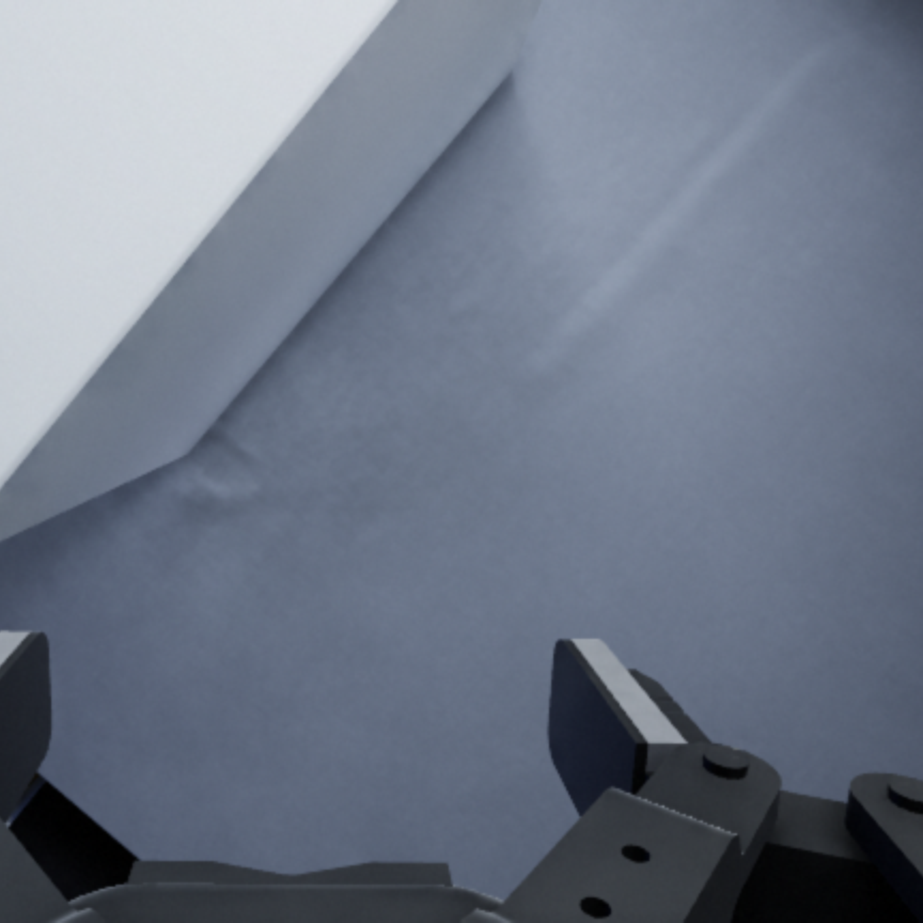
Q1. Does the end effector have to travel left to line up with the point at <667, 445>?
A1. No

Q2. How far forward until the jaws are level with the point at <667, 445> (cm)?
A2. 27.4 cm in the pointing direction.

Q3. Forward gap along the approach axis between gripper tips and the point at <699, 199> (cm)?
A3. 28.1 cm or so.

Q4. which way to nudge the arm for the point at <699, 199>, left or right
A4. I'd say right.

